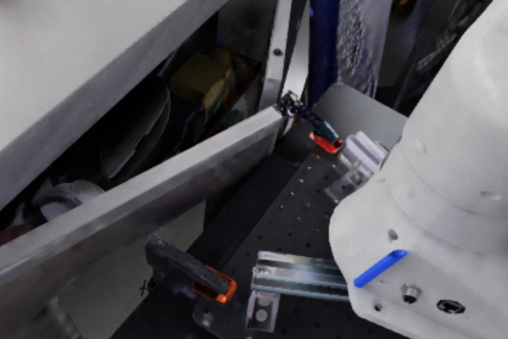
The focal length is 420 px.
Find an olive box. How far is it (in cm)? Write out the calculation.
Pixel: (212, 88)
Edges: (183, 64), (224, 99)
Apparent size = sqrt((224 - 183)^2 + (99 - 64)^2) = 54 px
Physical size ≈ 11.7 cm
Distance = focal length * physical size / apparent size = 420 * 11.7 / 54 = 91.0 cm
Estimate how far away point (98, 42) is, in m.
0.433
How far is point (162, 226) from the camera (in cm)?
49.5
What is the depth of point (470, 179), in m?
0.272
